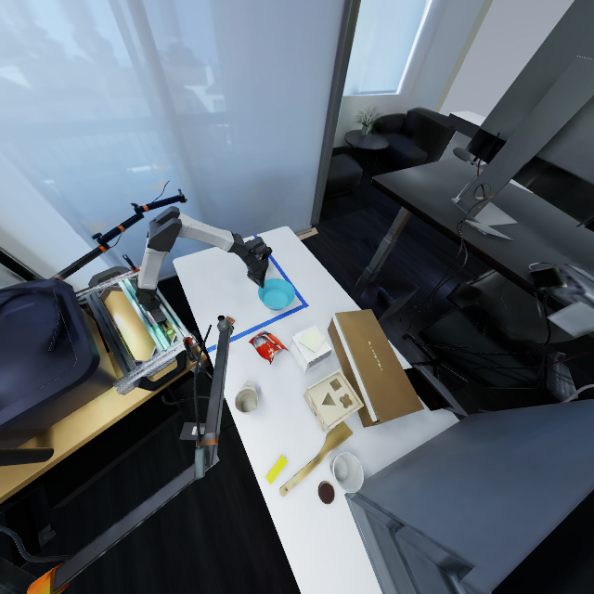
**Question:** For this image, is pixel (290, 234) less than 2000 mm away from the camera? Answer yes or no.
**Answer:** Yes

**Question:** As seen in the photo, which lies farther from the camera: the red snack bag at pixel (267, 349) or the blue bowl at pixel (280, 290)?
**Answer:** The blue bowl.

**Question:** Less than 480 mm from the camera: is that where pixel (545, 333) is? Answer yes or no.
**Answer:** No

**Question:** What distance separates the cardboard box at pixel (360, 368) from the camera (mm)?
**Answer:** Roughly 753 mm.

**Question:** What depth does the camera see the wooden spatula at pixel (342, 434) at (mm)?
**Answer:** That's 756 mm.

